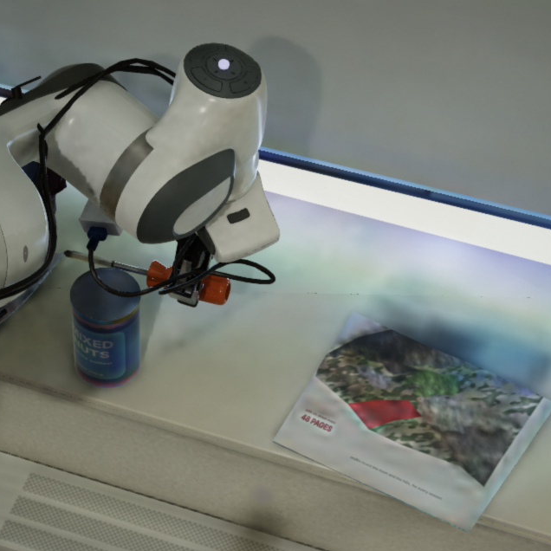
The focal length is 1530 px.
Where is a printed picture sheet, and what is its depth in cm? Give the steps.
Location: (419, 441)
Edge pixels: (313, 375), (513, 468)
Apparent size = √((513 - 313)² + (468 - 375)²) = 221 px
Real size ≈ 23.8 cm
Distance from the camera = focal length × real size / apparent size = 1530 × 23.8 / 221 = 164.8 cm
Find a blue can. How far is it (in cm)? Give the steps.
Location: (110, 321)
Edge pixels: (72, 329), (140, 329)
Apparent size = 140 - 72 = 68 px
Real size ≈ 7.1 cm
Distance from the camera = focal length × real size / apparent size = 1530 × 7.1 / 68 = 159.8 cm
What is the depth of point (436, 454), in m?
1.627
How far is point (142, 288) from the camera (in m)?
1.751
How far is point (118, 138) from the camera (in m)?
1.300
